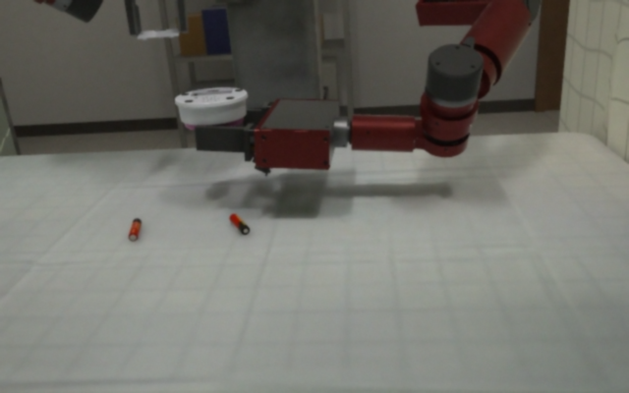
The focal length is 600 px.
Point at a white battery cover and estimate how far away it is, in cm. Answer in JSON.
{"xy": [152, 33], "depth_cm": 74.0}
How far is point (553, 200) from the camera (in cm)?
69.3
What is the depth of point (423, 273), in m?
0.560
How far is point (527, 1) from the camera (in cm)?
78.9
